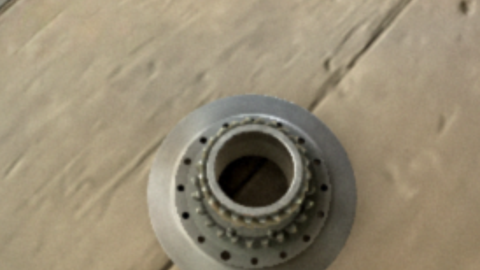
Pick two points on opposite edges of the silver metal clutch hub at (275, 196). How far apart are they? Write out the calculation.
Physical span: about 10.9 cm
Endpoints: (147, 196), (356, 196)
Span in the image = 356 - 147 = 209 px
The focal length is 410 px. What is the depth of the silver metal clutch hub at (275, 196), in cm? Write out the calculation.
Distance = focal length * physical span / span in the image = 410 * 10.9 / 209 = 21.4 cm
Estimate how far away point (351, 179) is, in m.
0.21
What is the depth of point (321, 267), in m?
0.19
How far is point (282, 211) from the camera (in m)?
0.17
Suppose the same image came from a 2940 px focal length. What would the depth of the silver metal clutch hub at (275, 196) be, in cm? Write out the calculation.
Distance = focal length * physical span / span in the image = 2940 * 10.9 / 209 = 153.3 cm
